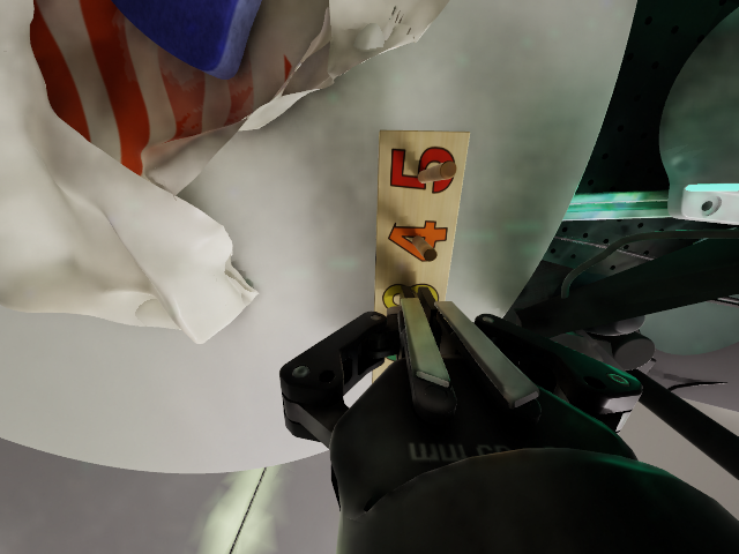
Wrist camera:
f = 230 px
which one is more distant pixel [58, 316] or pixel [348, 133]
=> pixel [58, 316]
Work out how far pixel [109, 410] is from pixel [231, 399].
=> 16.4 centimeters
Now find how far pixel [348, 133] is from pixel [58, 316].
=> 36.0 centimeters
